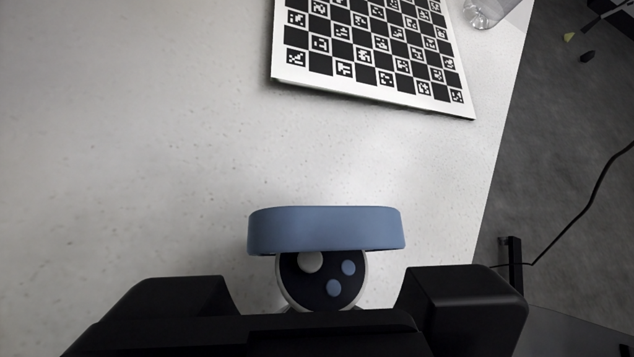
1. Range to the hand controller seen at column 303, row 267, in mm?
The camera is 115 millimeters from the hand controller seen at column 303, row 267.
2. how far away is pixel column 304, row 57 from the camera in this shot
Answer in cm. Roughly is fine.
That's 25 centimeters.
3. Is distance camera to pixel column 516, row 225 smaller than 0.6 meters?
No
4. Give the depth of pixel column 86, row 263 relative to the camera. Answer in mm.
Around 171 millimeters.
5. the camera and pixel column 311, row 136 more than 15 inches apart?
No
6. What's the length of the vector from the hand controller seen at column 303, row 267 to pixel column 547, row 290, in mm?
1955 millimeters or so.
